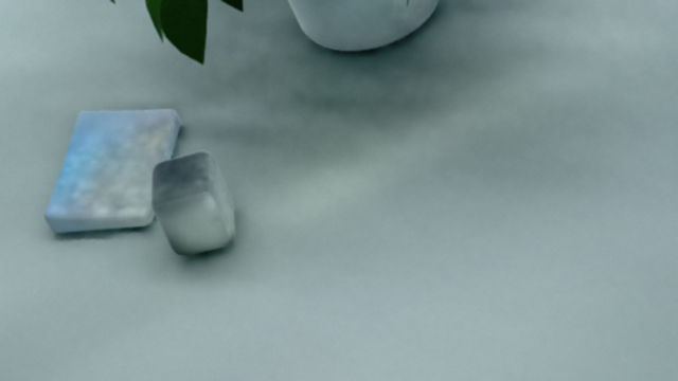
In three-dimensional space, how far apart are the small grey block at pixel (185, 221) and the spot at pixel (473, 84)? They're about 259 mm apart.
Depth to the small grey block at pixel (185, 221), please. Roughly 1147 mm.
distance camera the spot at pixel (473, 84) Around 1236 mm.
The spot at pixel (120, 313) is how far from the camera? 1155 mm or so.
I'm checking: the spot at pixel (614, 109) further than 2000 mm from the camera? no
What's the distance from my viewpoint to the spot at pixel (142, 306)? Somewhere near 1155 mm.
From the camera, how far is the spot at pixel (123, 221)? I'd estimate 1210 mm.
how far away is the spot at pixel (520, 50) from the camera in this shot The depth is 1250 mm.
